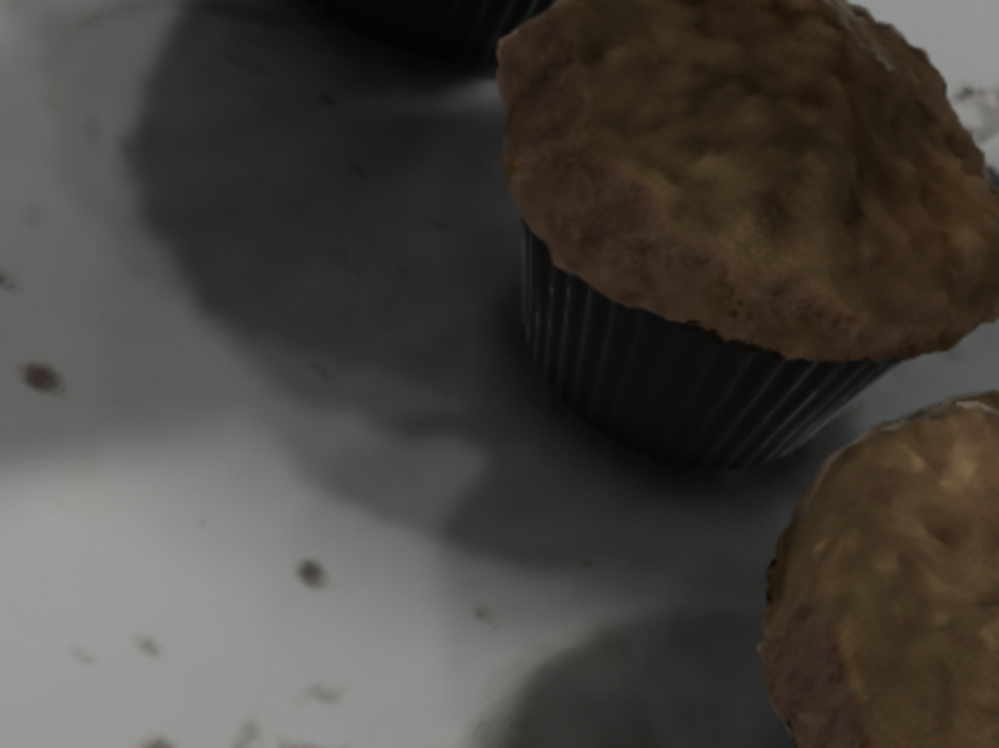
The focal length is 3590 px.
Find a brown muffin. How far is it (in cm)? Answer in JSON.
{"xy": [874, 233], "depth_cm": 49.2}
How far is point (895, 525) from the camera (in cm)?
46.3
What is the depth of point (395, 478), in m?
0.50
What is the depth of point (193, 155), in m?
0.53
